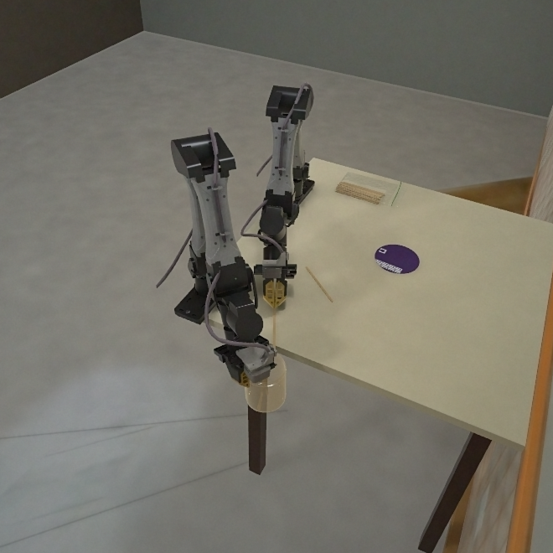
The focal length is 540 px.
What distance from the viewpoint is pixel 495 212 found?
160.8 cm

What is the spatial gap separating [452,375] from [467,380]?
3.0 centimetres

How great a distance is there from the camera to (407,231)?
1527 millimetres

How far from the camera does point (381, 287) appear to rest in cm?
135.4

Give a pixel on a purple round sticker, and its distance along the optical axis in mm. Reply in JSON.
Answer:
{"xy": [404, 264], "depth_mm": 1419}

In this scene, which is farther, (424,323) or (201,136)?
(424,323)

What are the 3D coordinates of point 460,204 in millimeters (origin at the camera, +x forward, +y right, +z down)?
(1633, 561, -218)

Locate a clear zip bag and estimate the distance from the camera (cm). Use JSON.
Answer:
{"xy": [354, 190], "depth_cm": 165.6}

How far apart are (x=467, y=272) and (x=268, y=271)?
558 millimetres

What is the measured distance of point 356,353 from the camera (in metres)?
1.198

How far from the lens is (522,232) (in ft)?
5.047

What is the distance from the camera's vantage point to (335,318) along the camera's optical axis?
4.175 feet

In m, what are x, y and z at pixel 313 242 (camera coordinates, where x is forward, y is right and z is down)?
(1.480, 0.102, -0.093)

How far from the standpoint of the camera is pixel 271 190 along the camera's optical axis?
1287 mm

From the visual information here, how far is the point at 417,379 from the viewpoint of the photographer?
1.149 metres

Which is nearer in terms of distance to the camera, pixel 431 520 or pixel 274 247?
pixel 274 247

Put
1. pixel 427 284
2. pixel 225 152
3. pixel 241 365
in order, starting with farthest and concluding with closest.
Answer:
1. pixel 427 284
2. pixel 241 365
3. pixel 225 152

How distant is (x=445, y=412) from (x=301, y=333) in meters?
0.350

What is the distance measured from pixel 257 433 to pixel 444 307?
2.203 ft
